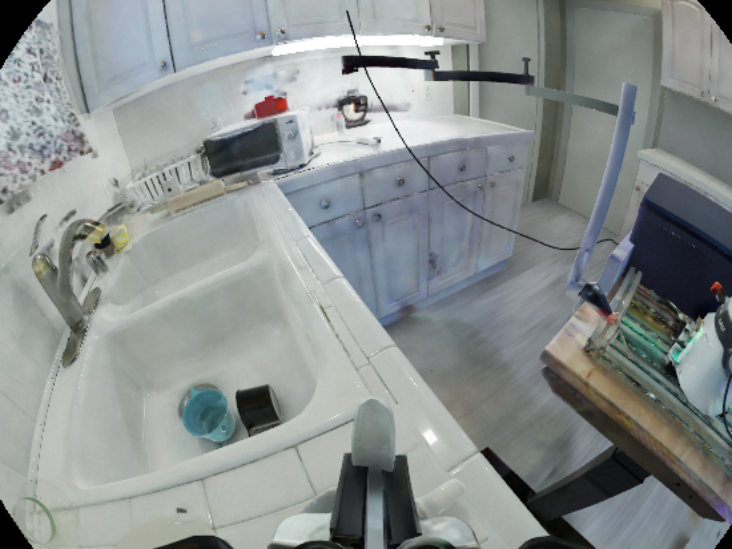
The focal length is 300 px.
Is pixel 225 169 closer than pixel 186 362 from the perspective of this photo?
No

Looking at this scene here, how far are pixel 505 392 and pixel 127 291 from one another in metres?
1.466

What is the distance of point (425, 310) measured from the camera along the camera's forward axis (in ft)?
5.357

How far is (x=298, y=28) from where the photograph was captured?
0.865 metres

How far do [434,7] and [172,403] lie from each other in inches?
70.66

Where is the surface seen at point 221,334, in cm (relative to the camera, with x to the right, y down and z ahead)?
(-31.4, 12.7, 58.3)

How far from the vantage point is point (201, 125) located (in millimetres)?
1150

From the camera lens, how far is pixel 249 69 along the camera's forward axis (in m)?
1.107

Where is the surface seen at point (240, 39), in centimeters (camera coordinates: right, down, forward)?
(-47.5, -88.4, 79.9)

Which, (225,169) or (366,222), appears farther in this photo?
(366,222)

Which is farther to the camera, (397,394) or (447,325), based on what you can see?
(447,325)

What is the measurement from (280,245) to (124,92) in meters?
0.970

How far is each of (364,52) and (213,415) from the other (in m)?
1.687

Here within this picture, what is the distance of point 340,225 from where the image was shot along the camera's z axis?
109.7 centimetres

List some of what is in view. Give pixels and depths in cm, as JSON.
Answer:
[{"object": "cupboard door", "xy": [139, 52], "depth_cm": 63.7}, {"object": "base cabinet door", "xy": [394, 279], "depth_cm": 138.0}, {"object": "red cylinder", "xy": [277, 108], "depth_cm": 88.5}, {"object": "drawer", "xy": [336, 192], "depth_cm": 101.8}]

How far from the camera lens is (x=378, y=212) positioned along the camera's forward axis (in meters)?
1.142

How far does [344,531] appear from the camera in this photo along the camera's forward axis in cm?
4.3

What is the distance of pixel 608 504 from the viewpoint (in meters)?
0.624
